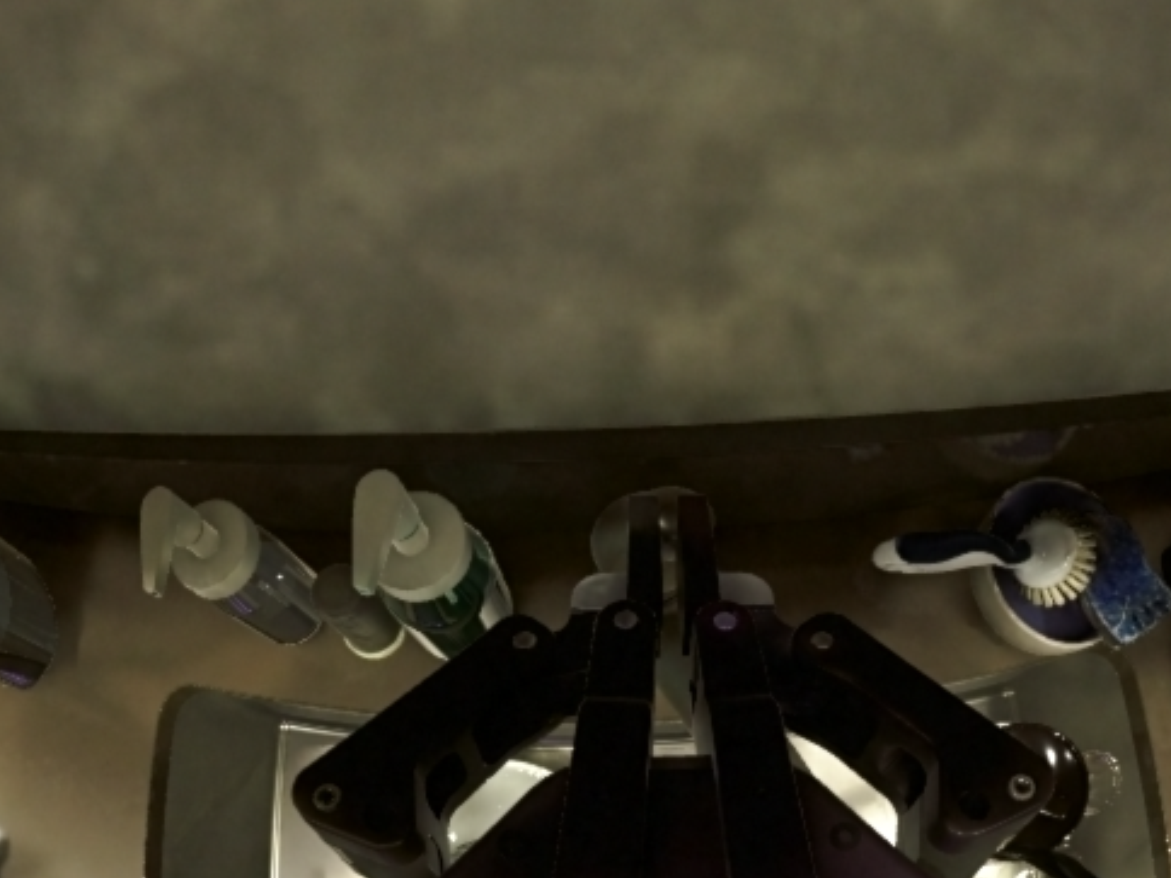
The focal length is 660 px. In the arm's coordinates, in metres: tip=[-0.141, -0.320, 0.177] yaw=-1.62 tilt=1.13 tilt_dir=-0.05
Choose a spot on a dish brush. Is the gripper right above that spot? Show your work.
Dish brush: pixel (1031, 562)
Spot straight below the gripper: (659, 647)
Error right in the picture: about 0.248 m
Error up in the picture: about 0.052 m
Picture right, in the arm's axes = (cos(yaw), sin(yaw)) = (cos(-1.62), sin(-1.62)) = (-0.049, -0.999)
Picture up, in the arm's axes = (-sin(yaw), cos(yaw)) = (0.999, -0.049)
Move = error right * picture right + error up * picture up = 0.248 * (-0.049, -0.999) + 0.052 * (0.999, -0.049) = (0.040, -0.250) m
Goal = tip + move = (-0.141, -0.320) + (0.040, -0.250) = (-0.101, -0.570) m
Distance to move = sqrt(0.040^2 + (-0.250)^2) = 0.253 m
Lined up (within 0.02 m)? 0.253 >= 0.02, so no
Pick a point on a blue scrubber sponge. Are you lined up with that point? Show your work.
Blue scrubber sponge: pixel (1116, 610)
Spot straight below the gripper: (659, 647)
Error right in the picture: about 0.303 m
Error up in the picture: about 0.006 m
Picture right, in the arm's axes = (cos(yaw), sin(yaw)) = (cos(-1.62), sin(-1.62)) = (-0.049, -0.999)
Picture up, in the arm's axes = (-sin(yaw), cos(yaw)) = (0.999, -0.049)
Move = error right * picture right + error up * picture up = 0.303 * (-0.049, -0.999) + 0.006 * (0.999, -0.049) = (-0.009, -0.303) m
Goal = tip + move = (-0.141, -0.320) + (-0.009, -0.303) = (-0.150, -0.623) m
Distance to move = sqrt((-0.009)^2 + (-0.303)^2) = 0.303 m
Lined up (within 0.02 m)? 0.303 >= 0.02, so no
